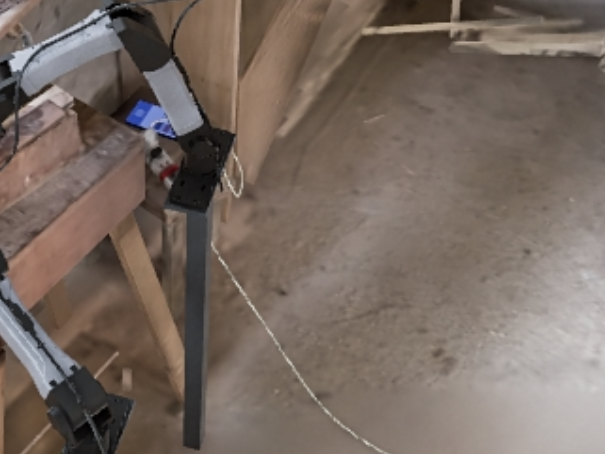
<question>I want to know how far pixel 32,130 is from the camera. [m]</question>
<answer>Judging by eye, pixel 32,130 is 2.4 meters from the camera.</answer>
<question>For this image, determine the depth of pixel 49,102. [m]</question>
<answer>Pixel 49,102 sits 2.4 meters from the camera.</answer>
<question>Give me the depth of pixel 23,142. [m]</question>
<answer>In camera coordinates, pixel 23,142 has a depth of 2.4 meters.</answer>
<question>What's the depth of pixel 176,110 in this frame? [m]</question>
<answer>Relative to the camera, pixel 176,110 sits at a depth of 2.4 meters.</answer>
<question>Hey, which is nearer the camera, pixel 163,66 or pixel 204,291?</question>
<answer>Out of pixel 163,66 and pixel 204,291, closest to the camera is pixel 163,66.</answer>
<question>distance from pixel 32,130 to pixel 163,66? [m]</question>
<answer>The distance from pixel 32,130 to pixel 163,66 is 0.3 meters.</answer>
